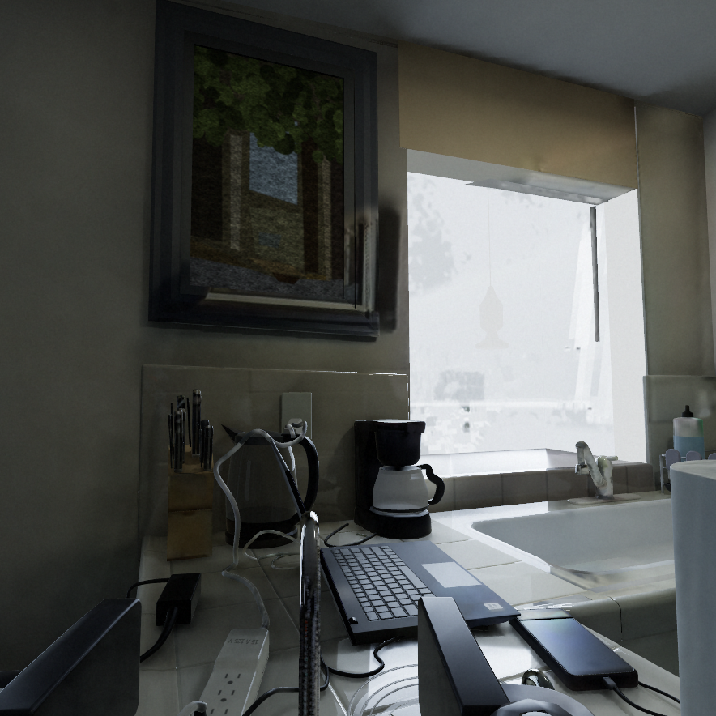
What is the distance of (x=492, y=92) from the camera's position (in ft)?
4.897

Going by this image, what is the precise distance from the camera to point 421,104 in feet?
4.595

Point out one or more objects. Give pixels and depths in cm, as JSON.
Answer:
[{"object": "black appliance", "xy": [380, 434], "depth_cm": 112.9}, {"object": "metal paper towel holder", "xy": [309, 685], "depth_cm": 11.5}, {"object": "dish rack", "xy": [671, 459], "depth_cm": 153.8}]

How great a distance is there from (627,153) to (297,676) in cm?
177.9

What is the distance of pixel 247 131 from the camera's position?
1.225 metres

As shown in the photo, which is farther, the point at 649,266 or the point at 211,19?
the point at 649,266

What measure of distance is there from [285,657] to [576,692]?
323 mm

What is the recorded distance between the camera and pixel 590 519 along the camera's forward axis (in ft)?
4.468

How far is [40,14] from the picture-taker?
3.560 ft

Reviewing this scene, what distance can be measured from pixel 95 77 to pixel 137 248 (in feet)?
1.295

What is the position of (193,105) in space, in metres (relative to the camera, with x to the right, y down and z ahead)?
(-0.389, -0.597, 1.186)

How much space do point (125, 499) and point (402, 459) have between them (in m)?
0.609

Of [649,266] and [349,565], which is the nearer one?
[349,565]

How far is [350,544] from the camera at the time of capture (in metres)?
1.036

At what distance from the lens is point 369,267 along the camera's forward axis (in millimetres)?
1296

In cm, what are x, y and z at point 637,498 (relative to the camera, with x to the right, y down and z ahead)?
(80.0, 40.3, 148.9)

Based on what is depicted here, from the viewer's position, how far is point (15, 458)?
40.15 inches

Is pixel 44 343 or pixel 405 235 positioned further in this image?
pixel 405 235
